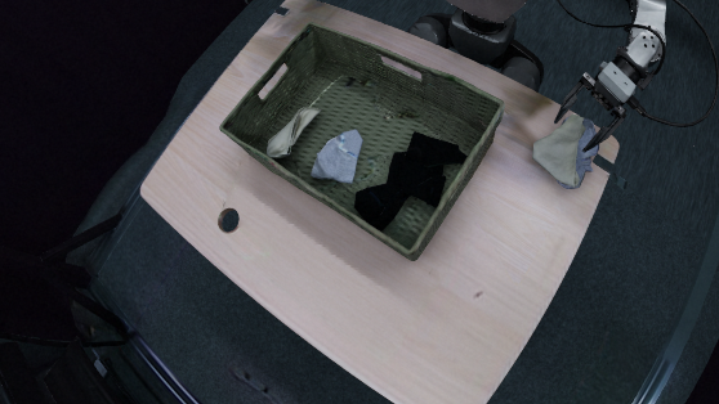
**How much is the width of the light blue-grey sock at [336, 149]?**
It measures about 68 millimeters.

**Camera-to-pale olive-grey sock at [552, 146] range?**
Its depth is about 584 millimeters.

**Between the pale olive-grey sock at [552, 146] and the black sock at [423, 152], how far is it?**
Somewhere around 228 millimeters.

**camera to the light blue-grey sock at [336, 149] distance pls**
Around 667 millimeters.

